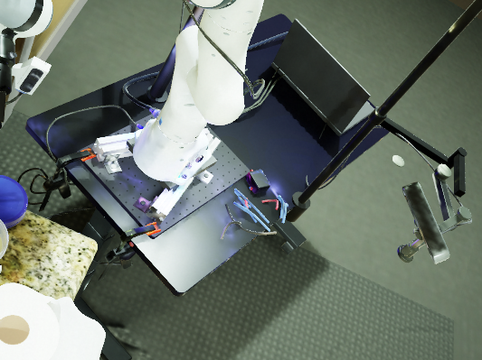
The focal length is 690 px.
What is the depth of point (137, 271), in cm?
252.1
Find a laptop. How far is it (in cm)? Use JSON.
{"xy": [326, 99], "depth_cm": 225.9}
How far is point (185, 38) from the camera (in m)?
1.557
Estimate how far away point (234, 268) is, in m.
2.733
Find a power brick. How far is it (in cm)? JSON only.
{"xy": [257, 176], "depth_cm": 198.4}
